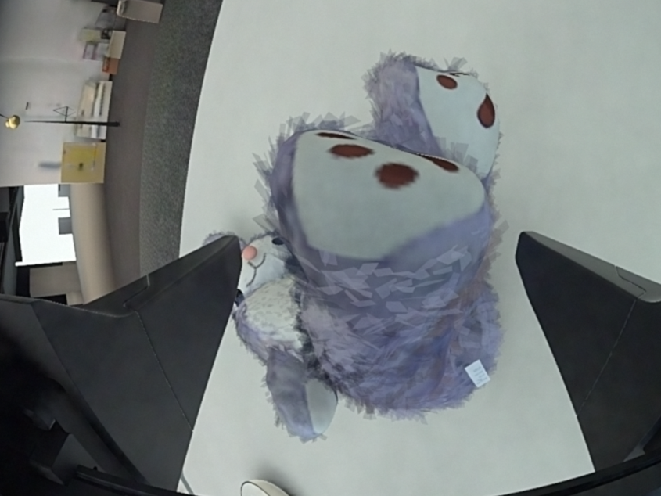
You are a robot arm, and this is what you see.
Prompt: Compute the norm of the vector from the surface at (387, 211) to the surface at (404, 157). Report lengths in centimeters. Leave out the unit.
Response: 2

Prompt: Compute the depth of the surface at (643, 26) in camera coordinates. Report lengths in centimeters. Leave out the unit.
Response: 13

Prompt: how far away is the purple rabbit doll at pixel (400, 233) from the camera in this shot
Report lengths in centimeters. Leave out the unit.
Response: 8

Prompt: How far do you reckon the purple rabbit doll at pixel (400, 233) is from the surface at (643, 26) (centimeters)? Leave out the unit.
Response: 20

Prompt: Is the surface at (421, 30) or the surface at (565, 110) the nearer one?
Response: surface at (565, 110)

